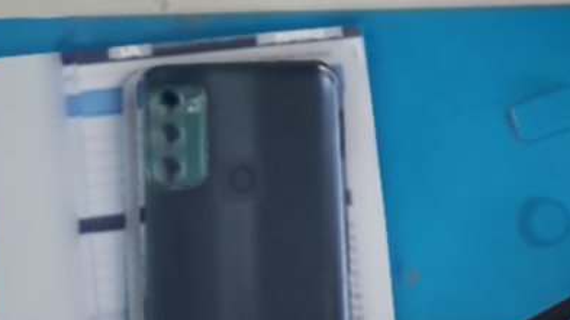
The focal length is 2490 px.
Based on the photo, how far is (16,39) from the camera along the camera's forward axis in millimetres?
929

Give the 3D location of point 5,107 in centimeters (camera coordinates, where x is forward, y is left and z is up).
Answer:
(92.3, 10.4, 1.9)

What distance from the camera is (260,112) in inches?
36.12

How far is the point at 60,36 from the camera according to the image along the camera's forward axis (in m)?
0.929

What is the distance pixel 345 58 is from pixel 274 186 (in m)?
0.055

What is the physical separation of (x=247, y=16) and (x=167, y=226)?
0.279ft

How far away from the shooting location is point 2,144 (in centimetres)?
92.2

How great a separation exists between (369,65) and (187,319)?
117 millimetres

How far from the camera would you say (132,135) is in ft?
3.028

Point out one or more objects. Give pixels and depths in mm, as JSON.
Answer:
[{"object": "dark phone", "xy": [241, 310], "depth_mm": 911}]

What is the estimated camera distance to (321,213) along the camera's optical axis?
915 mm

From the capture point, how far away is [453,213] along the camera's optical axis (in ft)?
3.037

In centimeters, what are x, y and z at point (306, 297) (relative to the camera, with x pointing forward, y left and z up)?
(91.2, -0.8, -5.0)

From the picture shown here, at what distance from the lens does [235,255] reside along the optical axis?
913 mm

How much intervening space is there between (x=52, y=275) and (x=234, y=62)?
0.103m
